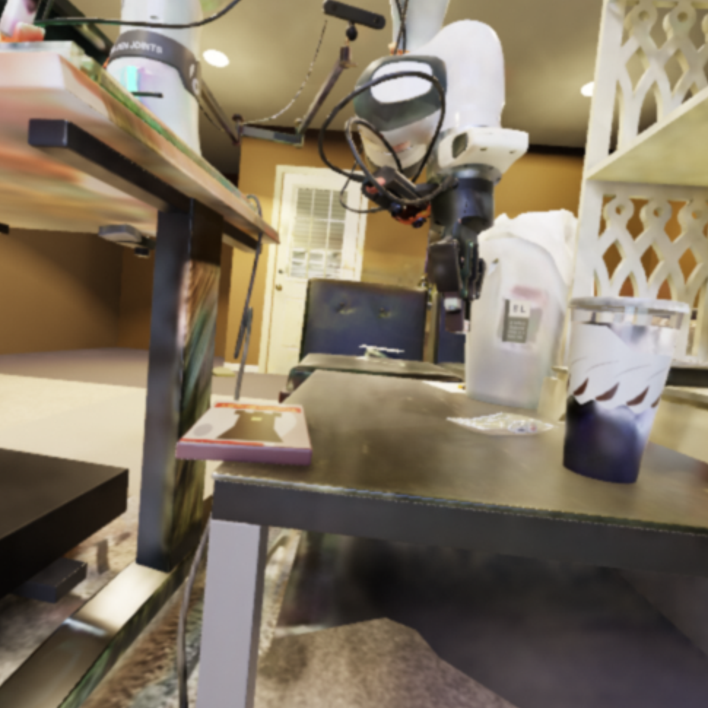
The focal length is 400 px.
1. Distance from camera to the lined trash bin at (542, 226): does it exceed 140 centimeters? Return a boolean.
False
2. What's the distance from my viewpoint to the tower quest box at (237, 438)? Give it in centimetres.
32.5
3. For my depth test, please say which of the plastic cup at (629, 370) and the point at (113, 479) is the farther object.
point at (113, 479)
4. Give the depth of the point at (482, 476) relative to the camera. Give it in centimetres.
34.5
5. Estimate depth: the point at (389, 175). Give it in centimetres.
47.2
